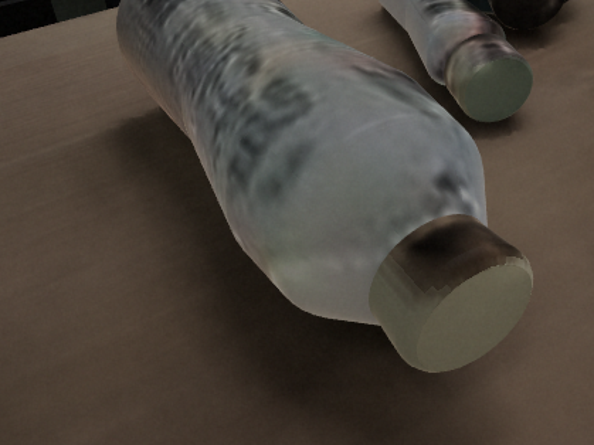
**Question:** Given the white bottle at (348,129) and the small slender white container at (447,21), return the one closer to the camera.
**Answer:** the white bottle

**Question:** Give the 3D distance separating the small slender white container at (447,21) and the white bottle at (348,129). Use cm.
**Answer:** 14.9 cm

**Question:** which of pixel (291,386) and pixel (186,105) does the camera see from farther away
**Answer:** pixel (186,105)

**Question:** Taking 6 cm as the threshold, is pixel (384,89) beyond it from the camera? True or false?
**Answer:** true

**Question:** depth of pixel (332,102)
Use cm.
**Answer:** 13.1 cm

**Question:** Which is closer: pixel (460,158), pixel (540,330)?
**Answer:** pixel (460,158)

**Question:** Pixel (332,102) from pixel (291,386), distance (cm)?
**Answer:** 6.9 cm

